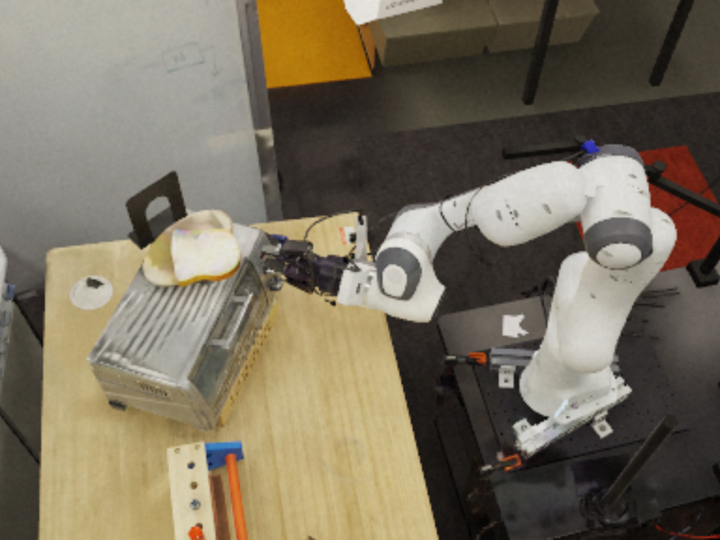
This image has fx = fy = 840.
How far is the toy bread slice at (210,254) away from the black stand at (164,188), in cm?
about 16 cm
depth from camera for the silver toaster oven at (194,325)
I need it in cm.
about 165 cm
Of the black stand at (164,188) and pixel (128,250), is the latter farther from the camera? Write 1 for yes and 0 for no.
1
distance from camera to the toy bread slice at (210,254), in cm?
about 169 cm
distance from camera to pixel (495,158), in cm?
about 336 cm
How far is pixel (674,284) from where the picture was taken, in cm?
about 214 cm
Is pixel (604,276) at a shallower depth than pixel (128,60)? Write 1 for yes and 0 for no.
1
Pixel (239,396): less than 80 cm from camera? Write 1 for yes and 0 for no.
0
